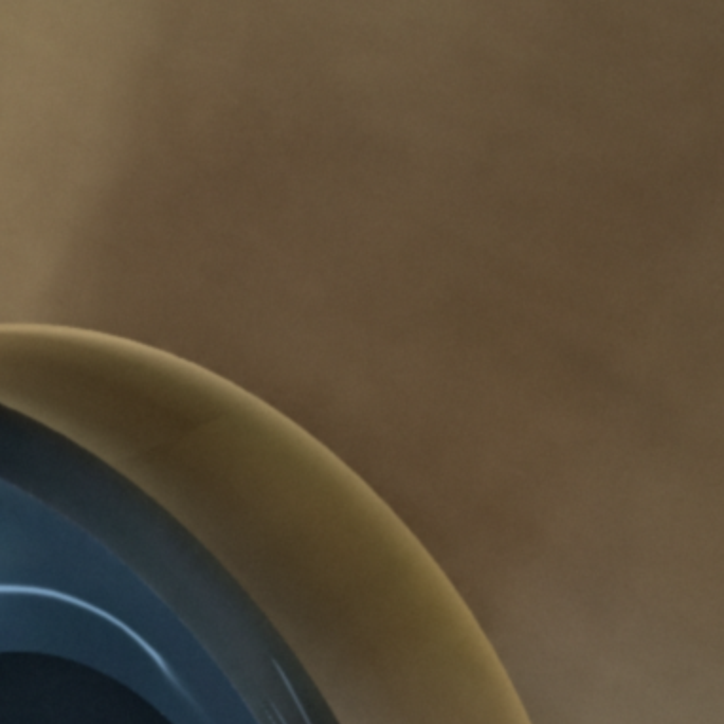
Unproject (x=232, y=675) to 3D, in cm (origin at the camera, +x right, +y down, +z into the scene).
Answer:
(-0.8, 1.9, 10.5)

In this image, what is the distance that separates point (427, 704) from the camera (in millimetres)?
111

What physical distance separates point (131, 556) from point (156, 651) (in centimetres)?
2.7

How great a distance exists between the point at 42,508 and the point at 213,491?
20 mm

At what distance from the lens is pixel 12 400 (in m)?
0.118

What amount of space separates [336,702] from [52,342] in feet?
0.129

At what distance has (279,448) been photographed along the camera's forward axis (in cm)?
12.1

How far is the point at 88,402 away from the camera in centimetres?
12.0

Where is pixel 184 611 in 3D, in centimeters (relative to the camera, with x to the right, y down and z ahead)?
(-1.1, 1.5, 10.6)

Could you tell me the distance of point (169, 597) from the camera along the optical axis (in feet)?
0.351

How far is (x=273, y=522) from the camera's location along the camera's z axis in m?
0.114

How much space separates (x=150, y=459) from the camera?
11.5cm

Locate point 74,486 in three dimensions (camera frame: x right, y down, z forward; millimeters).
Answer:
(-18, 8, 110)

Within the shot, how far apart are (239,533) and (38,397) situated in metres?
0.018

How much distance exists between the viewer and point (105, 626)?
0.135 m

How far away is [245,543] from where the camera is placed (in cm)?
11.1

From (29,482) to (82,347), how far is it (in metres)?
0.019
